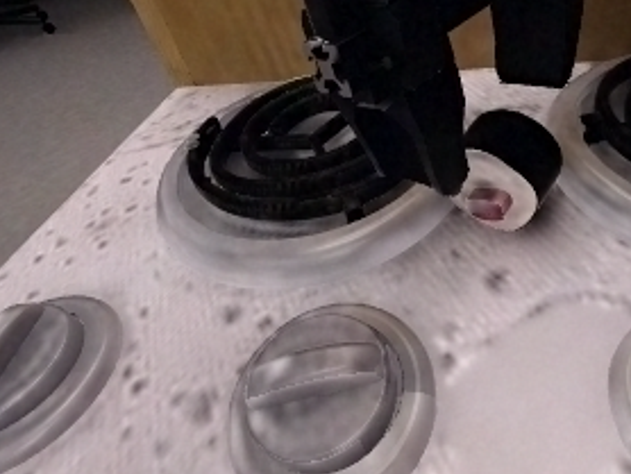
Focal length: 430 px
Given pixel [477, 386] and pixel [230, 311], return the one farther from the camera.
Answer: Pixel [230, 311] is more distant.
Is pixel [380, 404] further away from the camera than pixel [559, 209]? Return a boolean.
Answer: false
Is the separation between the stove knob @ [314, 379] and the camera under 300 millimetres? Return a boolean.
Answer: true
